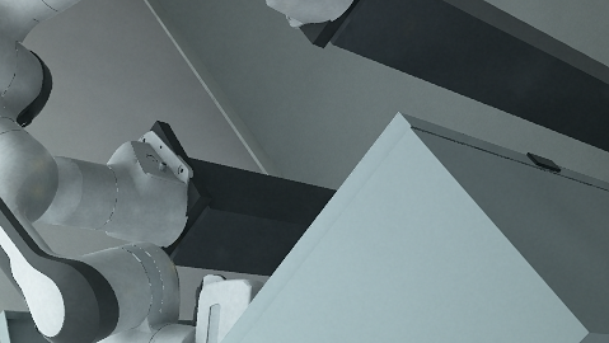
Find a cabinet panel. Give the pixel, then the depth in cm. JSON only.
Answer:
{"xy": [317, 234], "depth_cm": 83.7}

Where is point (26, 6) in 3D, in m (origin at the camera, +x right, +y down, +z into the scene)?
(-0.368, -0.217, 1.234)

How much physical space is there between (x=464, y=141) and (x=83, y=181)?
80.1 centimetres

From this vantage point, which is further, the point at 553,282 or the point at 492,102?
the point at 492,102

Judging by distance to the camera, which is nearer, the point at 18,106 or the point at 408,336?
the point at 408,336

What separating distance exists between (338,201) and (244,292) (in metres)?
0.232

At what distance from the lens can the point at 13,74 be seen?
48.75 inches

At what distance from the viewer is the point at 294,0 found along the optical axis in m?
1.398

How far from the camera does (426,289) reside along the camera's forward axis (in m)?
0.744

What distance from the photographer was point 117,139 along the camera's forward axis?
105.34 inches

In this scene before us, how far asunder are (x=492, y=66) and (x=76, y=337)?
0.994 meters

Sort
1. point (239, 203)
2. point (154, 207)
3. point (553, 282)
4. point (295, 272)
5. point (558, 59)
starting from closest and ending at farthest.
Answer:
1. point (553, 282)
2. point (295, 272)
3. point (154, 207)
4. point (239, 203)
5. point (558, 59)

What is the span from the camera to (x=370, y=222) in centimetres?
79.4

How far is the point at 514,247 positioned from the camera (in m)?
0.696

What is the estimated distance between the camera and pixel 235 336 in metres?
0.887

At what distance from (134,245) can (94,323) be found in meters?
0.129

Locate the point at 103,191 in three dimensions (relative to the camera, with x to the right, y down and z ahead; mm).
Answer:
(-323, 32, 1499)

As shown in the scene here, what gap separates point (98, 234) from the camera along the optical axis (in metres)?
2.240
